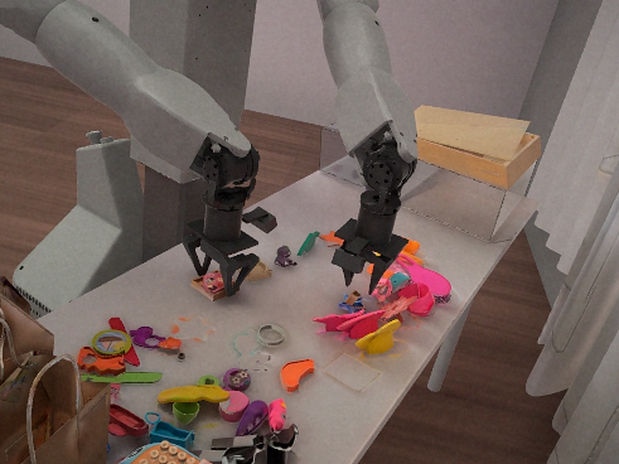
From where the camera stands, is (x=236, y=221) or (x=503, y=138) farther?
(x=503, y=138)

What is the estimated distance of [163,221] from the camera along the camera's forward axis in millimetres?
1296

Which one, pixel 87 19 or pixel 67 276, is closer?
pixel 87 19

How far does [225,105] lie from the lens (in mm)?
1200

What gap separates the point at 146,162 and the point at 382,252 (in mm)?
574

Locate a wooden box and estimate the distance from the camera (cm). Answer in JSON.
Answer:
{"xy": [499, 174], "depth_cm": 123.5}

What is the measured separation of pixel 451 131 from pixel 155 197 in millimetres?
680

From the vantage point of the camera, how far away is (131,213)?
1.440 metres

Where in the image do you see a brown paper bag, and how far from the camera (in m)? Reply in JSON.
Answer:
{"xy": [8, 435], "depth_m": 0.591}

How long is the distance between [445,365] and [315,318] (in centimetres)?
95.6

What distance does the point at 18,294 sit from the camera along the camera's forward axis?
2.012 feet

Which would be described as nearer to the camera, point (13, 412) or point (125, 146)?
point (13, 412)

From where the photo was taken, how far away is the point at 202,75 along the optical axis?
111.0 cm

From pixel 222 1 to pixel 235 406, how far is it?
0.709 meters

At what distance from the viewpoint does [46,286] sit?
1369 mm

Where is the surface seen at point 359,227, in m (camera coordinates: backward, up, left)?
(-0.919, 0.007, -0.077)

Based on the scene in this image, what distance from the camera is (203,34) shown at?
1.070 metres

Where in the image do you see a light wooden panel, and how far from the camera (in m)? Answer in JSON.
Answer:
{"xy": [506, 133], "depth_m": 1.428}

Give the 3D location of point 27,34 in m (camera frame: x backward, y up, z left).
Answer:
(-0.853, 0.280, 0.400)

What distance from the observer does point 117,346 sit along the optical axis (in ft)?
2.722
